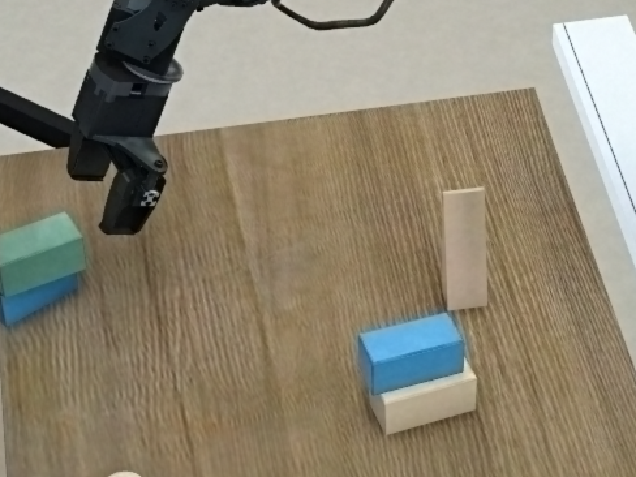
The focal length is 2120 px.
**Calculate the distance from the blue rectangular block at (425, 356) to the light wooden block at (396, 412). [m] Digits only.**
0.04

**Which is nearer in depth, the surface at (426, 160) or the light wooden block at (396, 412)?**
light wooden block at (396, 412)

**Estimate the camera's range to the blue rectangular block at (425, 356). [m] Digits only.**
1.33

**what is distance of the green rectangular block at (54, 239) to the camera
[m] Digits only.**
1.41

**The surface at (568, 370) is how far from the camera? [m] Digits only.**
1.39

**Please report the distance between the lens and the surface at (419, 322). [m] Digits only.**
1.35

**What is the Euclidean distance between the green rectangular block at (54, 239) and the surface at (301, 359)? [m] Digits only.**
0.18

